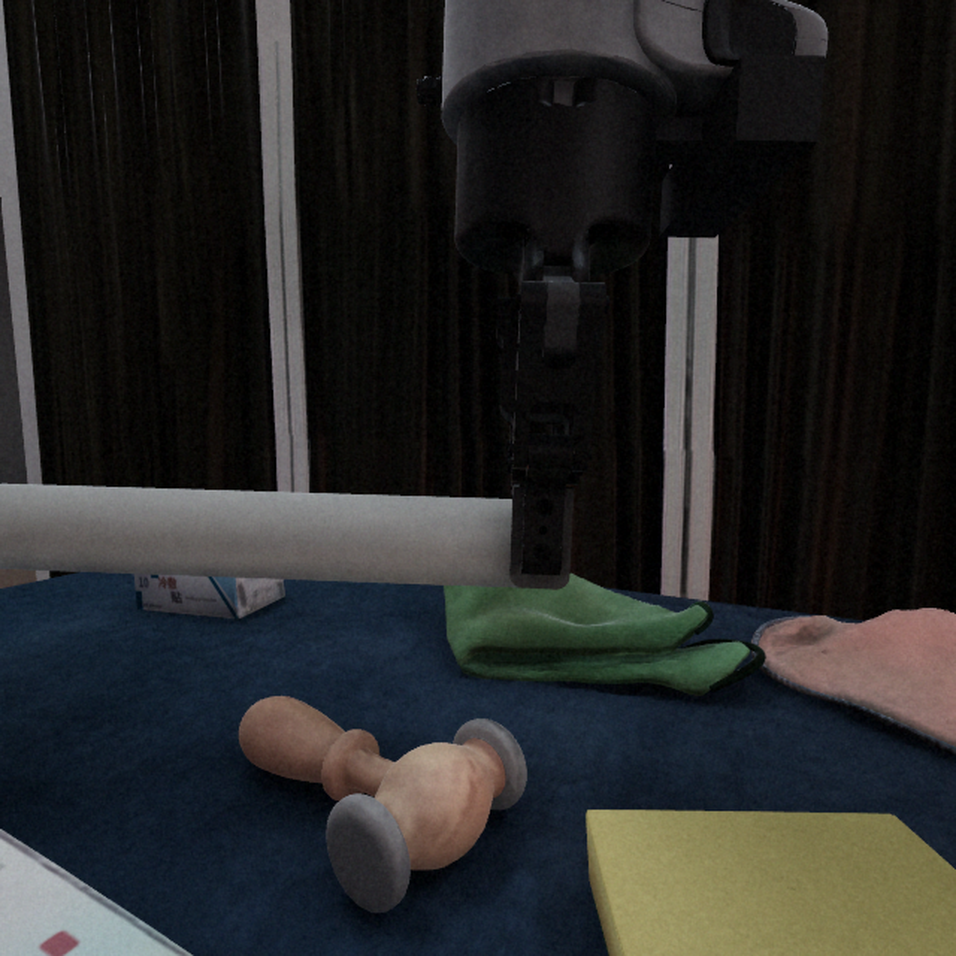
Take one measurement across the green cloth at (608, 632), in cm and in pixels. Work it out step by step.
Actual size ≈ 19.2 cm
Edge pixels: (446, 620), (755, 644)
Size in pixels = √((755 − 446)² + (644 − 620)²) = 310 px
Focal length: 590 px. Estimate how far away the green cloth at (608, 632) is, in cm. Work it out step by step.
Depth = focal length × actual size ÷ size in pixels = 590 × 19.2 ÷ 310 = 36.5 cm
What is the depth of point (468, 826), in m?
0.188
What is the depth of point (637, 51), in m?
0.189
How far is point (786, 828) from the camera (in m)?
0.179
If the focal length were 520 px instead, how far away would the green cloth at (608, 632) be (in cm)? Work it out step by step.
Depth = focal length × actual size ÷ size in pixels = 520 × 19.2 ÷ 310 = 32.2 cm
